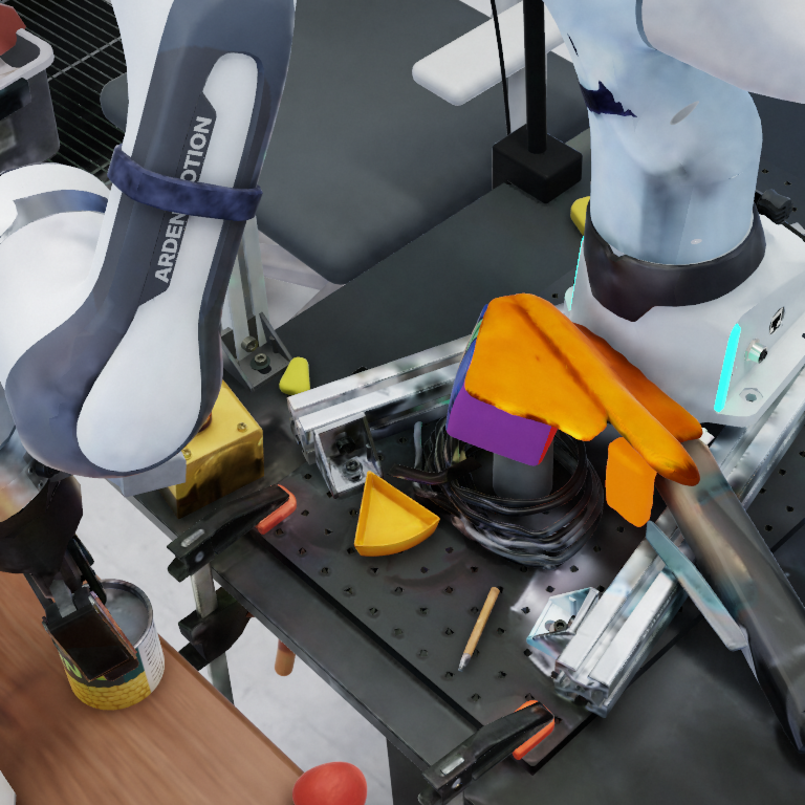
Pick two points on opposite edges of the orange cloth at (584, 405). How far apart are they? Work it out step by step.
Actual span ≈ 17.8 cm
Edges: (483, 324), (685, 485)
Span in pixels = √((685 - 483)² + (485 - 324)²) = 258 px
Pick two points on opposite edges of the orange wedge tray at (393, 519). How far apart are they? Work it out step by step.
Actual span ≈ 5.6 cm
Edges: (364, 555), (405, 494)
Span in pixels = √((405 - 364)² + (555 - 494)²) = 73 px
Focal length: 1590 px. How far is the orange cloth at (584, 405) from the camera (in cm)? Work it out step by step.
Depth = focal length · actual span / span in pixels = 1590 · 17.8 / 258 = 109.7 cm
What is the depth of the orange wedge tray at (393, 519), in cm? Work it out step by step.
Depth = focal length · actual span / span in pixels = 1590 · 5.6 / 73 = 122.0 cm
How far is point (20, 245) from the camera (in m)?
0.764
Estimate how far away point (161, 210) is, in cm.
68.9
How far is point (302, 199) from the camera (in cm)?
179.8
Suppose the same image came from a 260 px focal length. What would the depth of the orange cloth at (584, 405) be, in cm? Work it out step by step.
Depth = focal length · actual span / span in pixels = 260 · 17.8 / 258 = 17.9 cm
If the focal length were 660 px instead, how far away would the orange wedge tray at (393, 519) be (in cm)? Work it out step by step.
Depth = focal length · actual span / span in pixels = 660 · 5.6 / 73 = 50.6 cm
